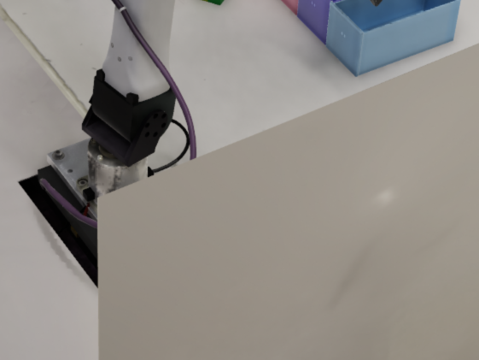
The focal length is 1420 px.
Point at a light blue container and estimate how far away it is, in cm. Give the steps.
Pixel: (429, 3)
Edges: (326, 44), (460, 3)
Apparent size = sqrt((460 - 326)^2 + (44 - 3)^2) = 140 px
Real size ≈ 19.1 cm
Depth = focal length * real size / apparent size = 1420 * 19.1 / 140 = 193.7 cm
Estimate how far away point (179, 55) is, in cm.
189.0
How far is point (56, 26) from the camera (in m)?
1.908
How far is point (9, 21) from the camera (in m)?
1.902
